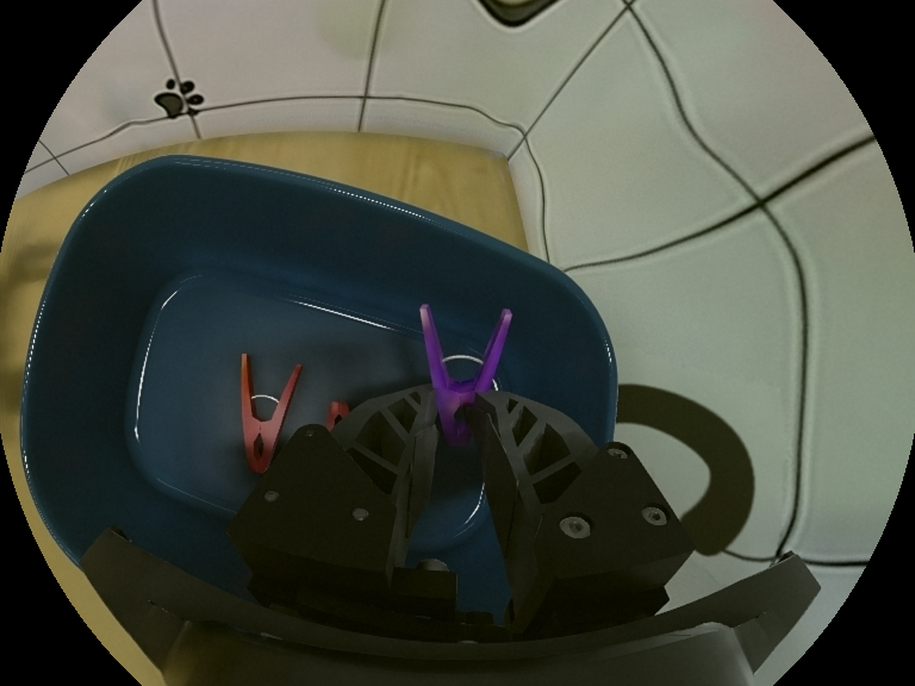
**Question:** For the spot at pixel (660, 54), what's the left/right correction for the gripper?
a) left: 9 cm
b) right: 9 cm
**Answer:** b

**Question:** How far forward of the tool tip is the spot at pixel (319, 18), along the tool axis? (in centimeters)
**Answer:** 3 cm

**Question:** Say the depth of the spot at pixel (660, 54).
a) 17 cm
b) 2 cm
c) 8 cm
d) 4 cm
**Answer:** c

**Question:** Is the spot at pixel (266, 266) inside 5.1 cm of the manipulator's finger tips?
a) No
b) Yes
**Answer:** a

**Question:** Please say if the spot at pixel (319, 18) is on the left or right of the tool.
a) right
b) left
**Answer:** b

